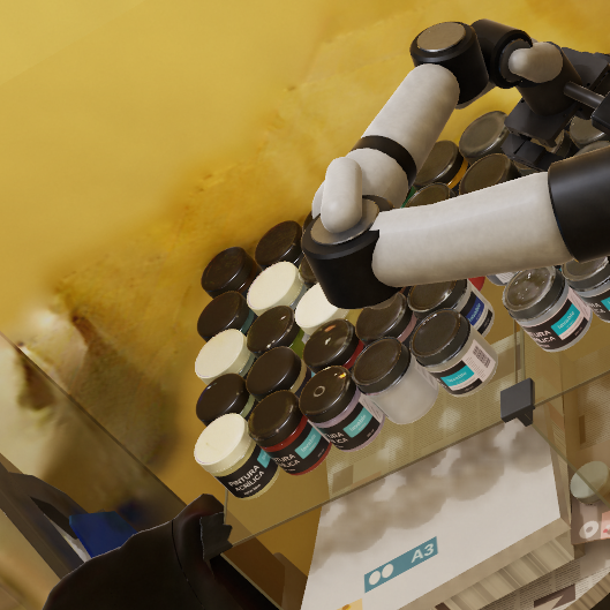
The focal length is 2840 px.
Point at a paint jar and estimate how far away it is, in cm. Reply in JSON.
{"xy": [472, 370], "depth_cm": 303.3}
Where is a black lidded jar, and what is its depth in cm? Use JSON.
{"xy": [565, 318], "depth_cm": 297.5}
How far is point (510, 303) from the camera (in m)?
2.986
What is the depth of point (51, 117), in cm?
329.9
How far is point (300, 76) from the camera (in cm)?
323.1
